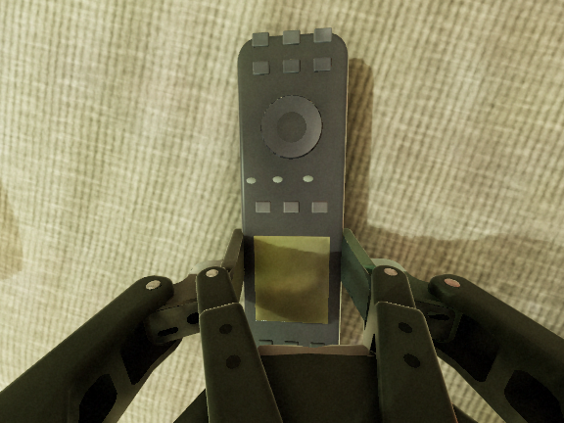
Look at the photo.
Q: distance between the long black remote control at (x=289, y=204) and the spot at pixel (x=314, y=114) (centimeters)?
approximately 4.3 cm
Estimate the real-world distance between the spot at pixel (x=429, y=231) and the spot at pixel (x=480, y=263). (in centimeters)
approximately 3.7 cm
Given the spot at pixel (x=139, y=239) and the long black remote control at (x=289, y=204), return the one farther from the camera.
the spot at pixel (x=139, y=239)
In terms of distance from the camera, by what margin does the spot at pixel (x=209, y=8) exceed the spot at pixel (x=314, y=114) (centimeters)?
approximately 2.2 cm
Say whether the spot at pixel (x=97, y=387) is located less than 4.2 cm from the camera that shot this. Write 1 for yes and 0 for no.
0
